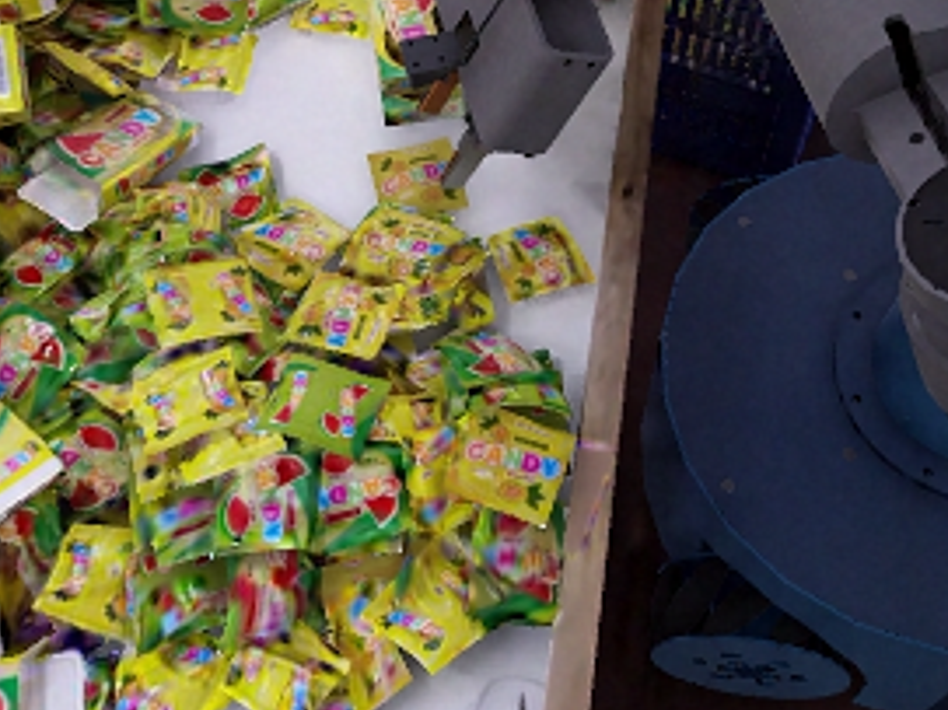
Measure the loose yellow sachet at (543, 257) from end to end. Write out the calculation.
Actual size ≈ 5.2 cm
Edge pixels: (500, 272), (577, 247)
Size in the image = √((577 − 500)² + (272 − 247)²) = 81 px
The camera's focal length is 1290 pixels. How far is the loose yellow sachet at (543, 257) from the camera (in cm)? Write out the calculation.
Depth = focal length × actual size / size in the image = 1290 × 5.2 / 81 = 82.8 cm
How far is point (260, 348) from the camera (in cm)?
76.3
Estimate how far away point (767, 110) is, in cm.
154.2
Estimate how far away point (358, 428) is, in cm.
72.3
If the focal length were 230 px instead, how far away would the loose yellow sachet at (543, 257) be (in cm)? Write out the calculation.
Depth = focal length × actual size / size in the image = 230 × 5.2 / 81 = 14.8 cm
